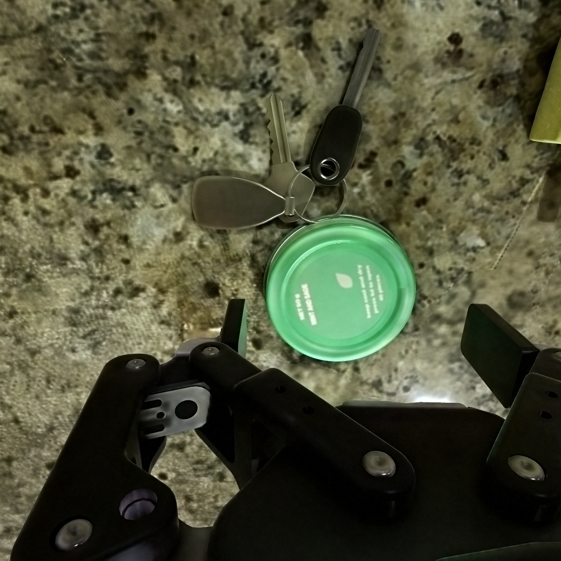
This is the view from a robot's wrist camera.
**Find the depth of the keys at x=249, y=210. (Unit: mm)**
Roughly 182mm.

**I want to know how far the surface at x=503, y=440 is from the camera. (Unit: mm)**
Roughly 76mm.

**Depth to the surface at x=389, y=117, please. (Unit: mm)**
Roughly 173mm.

